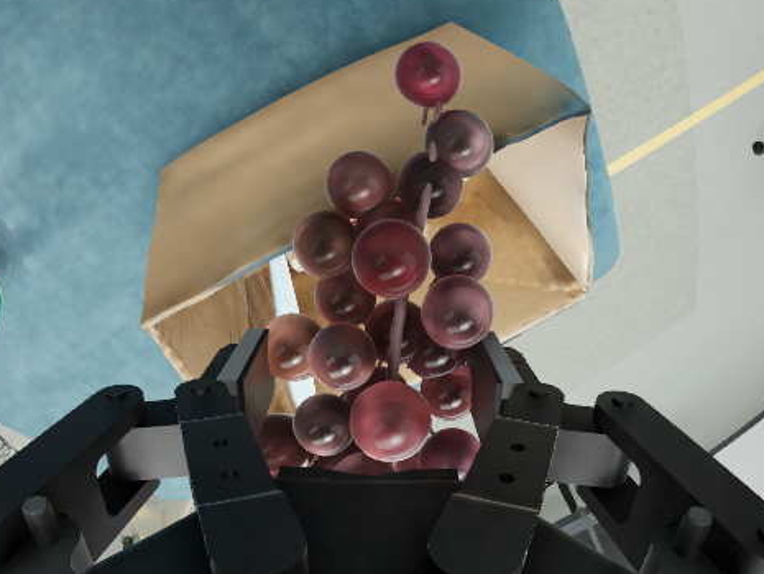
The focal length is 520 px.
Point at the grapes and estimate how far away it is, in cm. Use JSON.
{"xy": [362, 443], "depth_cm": 11.4}
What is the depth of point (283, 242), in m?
0.226
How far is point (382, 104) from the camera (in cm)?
28.6
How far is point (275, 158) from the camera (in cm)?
29.5
